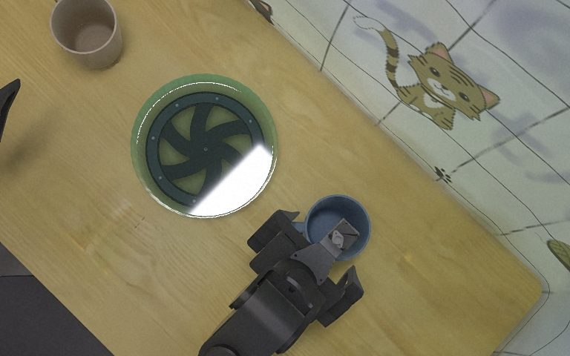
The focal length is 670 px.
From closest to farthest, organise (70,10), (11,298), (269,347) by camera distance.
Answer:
1. (269,347)
2. (70,10)
3. (11,298)

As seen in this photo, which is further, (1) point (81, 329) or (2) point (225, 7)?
(1) point (81, 329)

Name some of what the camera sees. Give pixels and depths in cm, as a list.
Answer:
- round green dish (191, 149): 96.7 cm
- beige mug (94, 37): 98.8 cm

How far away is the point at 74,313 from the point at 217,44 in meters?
0.442

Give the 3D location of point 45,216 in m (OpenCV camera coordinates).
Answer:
(-0.341, 0.055, 0.952)

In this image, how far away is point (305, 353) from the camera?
0.958m

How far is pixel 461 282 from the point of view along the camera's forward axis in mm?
990

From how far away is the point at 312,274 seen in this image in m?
0.756

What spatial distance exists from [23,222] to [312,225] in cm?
41.3

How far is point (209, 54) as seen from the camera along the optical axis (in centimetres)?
100.3

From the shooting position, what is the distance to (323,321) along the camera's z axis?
31.50 inches

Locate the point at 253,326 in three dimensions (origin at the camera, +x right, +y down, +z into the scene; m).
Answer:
(-0.032, 0.151, 0.679)

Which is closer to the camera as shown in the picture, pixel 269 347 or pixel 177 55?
pixel 269 347

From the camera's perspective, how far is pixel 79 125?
3.193 ft

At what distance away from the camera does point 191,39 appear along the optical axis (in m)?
1.004

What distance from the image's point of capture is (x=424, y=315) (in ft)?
3.213

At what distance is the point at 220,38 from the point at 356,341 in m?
0.491

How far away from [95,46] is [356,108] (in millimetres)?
399
